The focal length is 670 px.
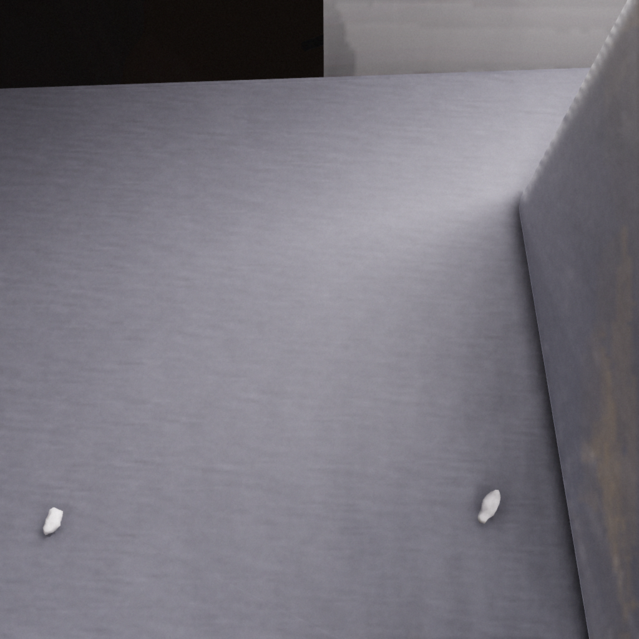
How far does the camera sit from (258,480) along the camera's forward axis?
170mm

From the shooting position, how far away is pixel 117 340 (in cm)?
18.2

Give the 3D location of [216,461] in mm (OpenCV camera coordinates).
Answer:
(-26, 36, 171)

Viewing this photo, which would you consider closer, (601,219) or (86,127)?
(601,219)

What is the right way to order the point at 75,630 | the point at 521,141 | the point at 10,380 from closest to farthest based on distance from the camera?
the point at 75,630 → the point at 10,380 → the point at 521,141

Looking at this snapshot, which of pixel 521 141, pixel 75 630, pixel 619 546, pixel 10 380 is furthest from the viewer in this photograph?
pixel 521 141

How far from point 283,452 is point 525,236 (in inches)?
3.48

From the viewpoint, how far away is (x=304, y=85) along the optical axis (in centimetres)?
20.9

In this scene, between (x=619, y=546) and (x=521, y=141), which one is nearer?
(x=619, y=546)

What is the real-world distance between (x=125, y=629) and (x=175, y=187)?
11.8cm

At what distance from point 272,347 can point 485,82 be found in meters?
0.11

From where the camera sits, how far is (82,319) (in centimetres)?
18.4

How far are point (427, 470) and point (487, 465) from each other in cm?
1.5

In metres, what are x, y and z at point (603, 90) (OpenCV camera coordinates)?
(0.056, -0.045, 0.133)

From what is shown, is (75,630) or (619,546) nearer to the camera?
(619,546)

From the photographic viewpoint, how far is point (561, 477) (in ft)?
0.56

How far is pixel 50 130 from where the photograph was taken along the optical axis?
0.671 feet

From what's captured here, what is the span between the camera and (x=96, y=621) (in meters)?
0.16

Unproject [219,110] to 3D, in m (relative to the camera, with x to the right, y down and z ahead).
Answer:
(-0.031, -0.064, 0.206)

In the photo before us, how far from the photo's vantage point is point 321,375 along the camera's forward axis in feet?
0.58

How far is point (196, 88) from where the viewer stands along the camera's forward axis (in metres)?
0.21

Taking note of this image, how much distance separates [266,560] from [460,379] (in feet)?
0.22

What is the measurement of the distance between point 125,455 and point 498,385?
0.10 metres
